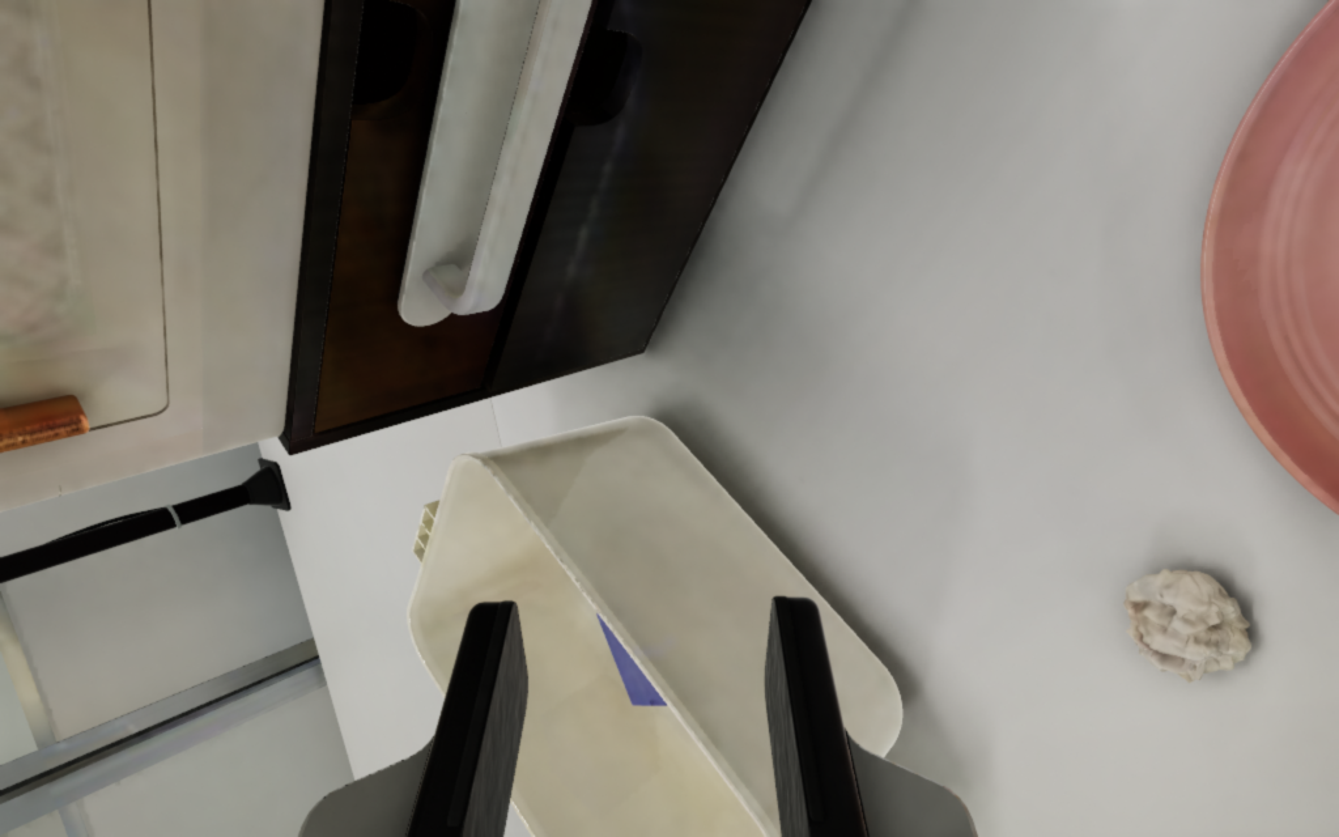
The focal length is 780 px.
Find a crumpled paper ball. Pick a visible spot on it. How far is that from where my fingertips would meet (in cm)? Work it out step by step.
Where the fingertips would meet: pixel (645, 632), depth ≈ 12.0 cm
Crumpled paper ball: pixel (1169, 625), depth ≈ 27.7 cm
Ahead = object depth − fingertip depth = 27.7 − 12.0 = 15.7 cm
Right of the fingertips ≈ 18.0 cm
Down from the fingertips ≈ 4.0 cm
Distance = √(ahead² + right² + down²) = √(15.7² + 18.0² + 4.0²) = 24.2 cm
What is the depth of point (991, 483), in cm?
34.0
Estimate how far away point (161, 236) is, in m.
0.226
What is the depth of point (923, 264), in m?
0.335
